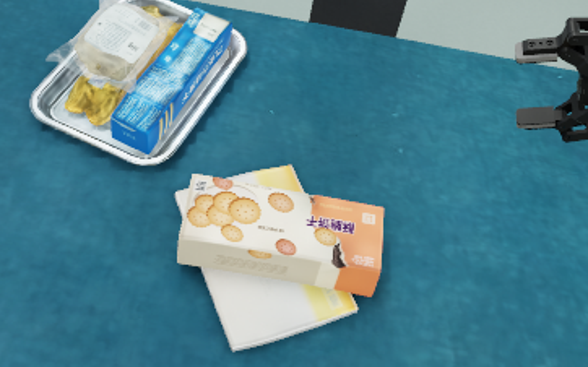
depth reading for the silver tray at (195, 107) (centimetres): 106.5
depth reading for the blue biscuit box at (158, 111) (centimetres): 100.4
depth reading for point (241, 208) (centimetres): 91.5
